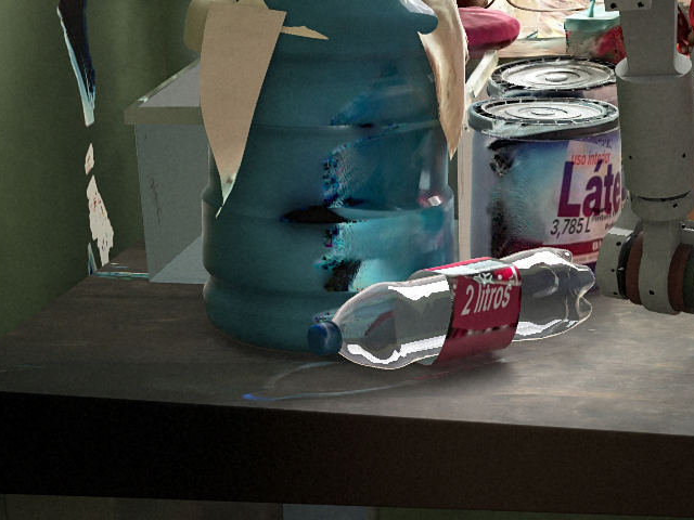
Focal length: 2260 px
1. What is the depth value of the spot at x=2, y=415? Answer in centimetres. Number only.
216
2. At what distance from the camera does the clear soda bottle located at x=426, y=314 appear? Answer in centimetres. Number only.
218
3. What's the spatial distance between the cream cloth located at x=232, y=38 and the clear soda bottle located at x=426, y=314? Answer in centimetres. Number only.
33
